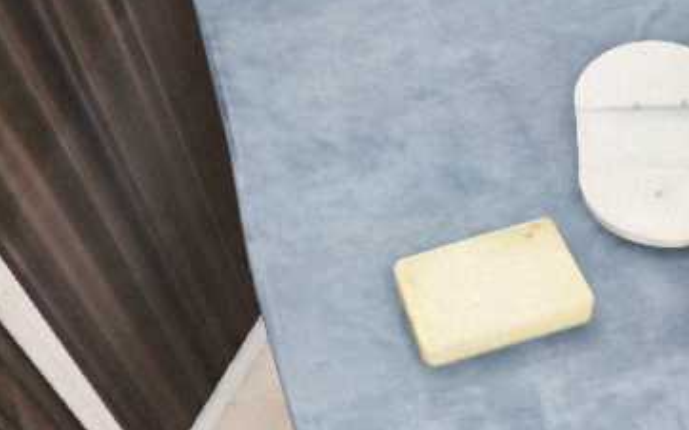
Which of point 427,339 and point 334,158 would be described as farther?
point 334,158

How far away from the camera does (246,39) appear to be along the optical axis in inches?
38.17

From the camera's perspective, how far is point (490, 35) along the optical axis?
0.938 meters

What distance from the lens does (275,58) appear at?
0.954m

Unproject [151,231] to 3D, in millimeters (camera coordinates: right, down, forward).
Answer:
(-207, 17, 1233)

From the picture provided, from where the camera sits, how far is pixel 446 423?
0.771 m

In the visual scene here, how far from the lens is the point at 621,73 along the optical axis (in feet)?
2.902

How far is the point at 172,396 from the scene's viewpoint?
1425mm

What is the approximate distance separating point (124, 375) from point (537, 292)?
25.57 inches

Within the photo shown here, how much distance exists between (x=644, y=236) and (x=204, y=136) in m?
0.587

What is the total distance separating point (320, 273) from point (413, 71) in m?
0.193

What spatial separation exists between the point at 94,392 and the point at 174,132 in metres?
0.293

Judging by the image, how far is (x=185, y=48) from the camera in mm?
1164

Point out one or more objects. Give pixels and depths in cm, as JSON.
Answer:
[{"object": "yellow sponge", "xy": [484, 271], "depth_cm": 79.1}]

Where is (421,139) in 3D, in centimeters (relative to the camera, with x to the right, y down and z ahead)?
(5.8, -5.7, 89.3)

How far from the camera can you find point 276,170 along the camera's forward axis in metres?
0.894
